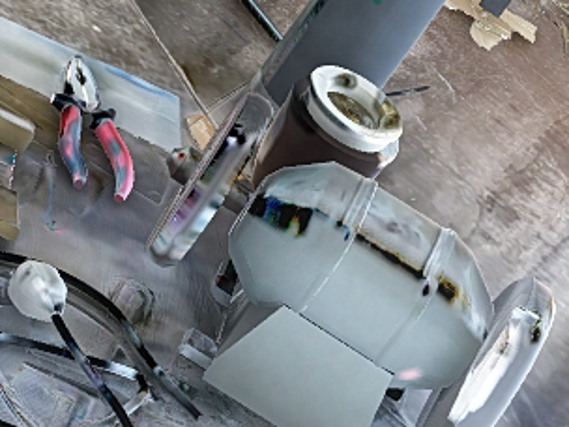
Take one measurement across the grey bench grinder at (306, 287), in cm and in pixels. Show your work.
Real size: about 30.1 cm
Opposite edges: (172, 198), (499, 415)
Size in the image = sqrt((499 - 172)^2 + (415 - 198)^2) = 392 px
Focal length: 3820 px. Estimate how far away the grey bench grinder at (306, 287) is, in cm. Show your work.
Distance from the camera = focal length * real size / size in the image = 3820 * 30.1 / 392 = 293.3 cm
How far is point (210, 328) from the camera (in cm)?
303.8
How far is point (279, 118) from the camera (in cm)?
320.2
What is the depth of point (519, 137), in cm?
357.6
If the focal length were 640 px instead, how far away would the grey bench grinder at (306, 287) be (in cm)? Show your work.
Distance from the camera = focal length * real size / size in the image = 640 * 30.1 / 392 = 49.1 cm
